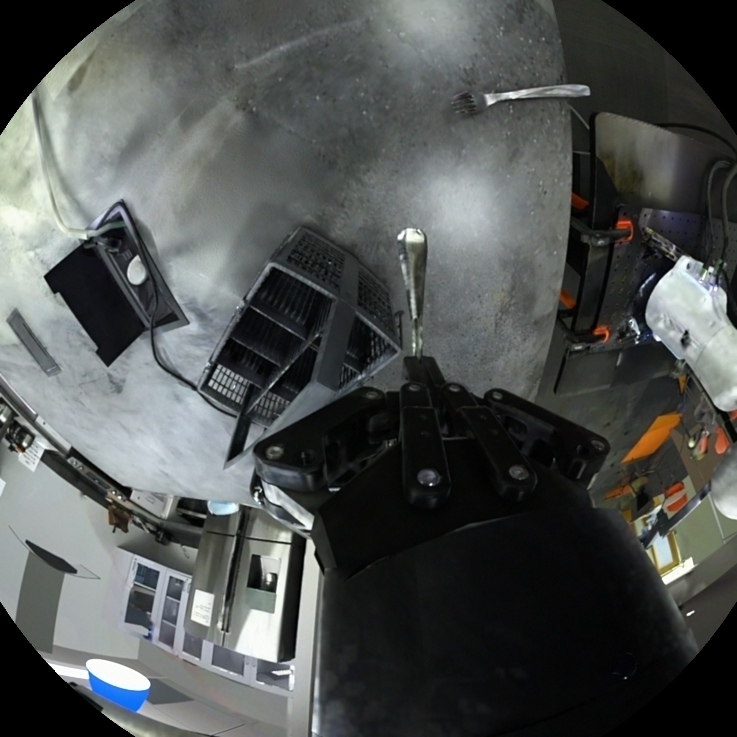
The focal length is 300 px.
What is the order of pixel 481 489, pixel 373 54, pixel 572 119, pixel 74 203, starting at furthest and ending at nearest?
pixel 572 119
pixel 74 203
pixel 373 54
pixel 481 489

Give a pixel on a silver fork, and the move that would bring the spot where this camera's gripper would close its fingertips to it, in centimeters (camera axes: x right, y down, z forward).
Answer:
[416,276], offset (0.2, -6.0, 1.0)

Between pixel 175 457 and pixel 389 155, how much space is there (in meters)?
0.95

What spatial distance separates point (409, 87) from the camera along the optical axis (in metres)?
0.20

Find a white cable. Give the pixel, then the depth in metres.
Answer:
(72, 234), 0.256 metres

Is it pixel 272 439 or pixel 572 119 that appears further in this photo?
pixel 572 119

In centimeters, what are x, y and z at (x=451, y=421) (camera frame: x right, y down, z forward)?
(3.6, 2.3, 12.5)

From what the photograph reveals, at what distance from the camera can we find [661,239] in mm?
284

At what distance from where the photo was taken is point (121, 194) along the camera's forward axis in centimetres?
25.7

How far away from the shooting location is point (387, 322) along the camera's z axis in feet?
1.00

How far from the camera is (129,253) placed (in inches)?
13.20

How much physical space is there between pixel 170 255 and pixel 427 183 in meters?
0.34

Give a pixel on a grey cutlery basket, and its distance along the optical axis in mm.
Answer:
[277, 337], 335 mm

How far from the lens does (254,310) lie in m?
0.33

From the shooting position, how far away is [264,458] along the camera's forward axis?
8.1cm

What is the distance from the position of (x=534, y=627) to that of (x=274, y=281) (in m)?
0.32

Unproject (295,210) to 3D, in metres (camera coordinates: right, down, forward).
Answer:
(-0.083, -0.179, 0.301)

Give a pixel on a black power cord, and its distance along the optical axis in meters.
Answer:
(150, 276), 0.334 meters

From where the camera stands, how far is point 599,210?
1.028ft

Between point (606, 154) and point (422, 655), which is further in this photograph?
point (606, 154)

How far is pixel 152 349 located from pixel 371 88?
1.684 feet
